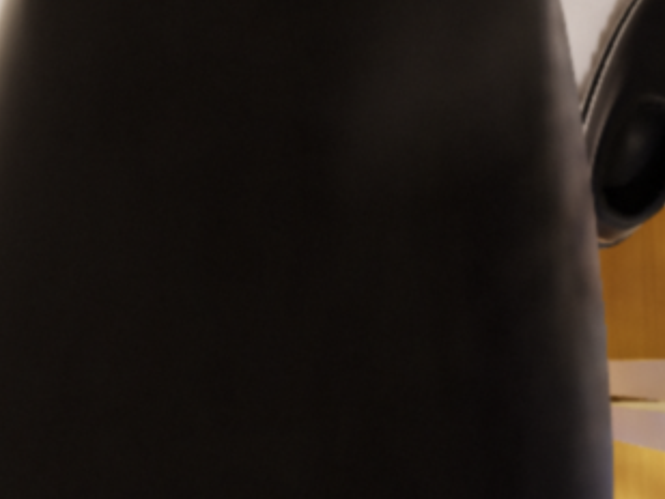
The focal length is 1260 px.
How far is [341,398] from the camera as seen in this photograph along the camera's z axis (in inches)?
4.74

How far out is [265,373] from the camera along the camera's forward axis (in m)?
0.121

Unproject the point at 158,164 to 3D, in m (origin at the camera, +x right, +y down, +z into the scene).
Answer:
(-0.018, -0.009, 0.131)

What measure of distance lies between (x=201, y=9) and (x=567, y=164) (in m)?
0.048

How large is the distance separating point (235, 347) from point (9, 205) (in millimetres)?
31

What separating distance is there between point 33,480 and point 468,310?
46mm

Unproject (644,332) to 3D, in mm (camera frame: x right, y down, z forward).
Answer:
(338, 90, 1383)

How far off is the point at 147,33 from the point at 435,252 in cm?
3.9

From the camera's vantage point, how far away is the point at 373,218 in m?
0.129

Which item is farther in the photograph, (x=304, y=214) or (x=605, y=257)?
(x=605, y=257)

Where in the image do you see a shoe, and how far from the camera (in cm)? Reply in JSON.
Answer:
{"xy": [648, 46], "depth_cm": 90.4}

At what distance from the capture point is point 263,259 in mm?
127

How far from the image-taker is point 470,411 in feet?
0.401

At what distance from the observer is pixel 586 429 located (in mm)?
133

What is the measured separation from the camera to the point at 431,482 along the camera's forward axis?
0.388ft

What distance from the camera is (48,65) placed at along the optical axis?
0.139m

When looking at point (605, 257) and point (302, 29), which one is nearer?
point (302, 29)
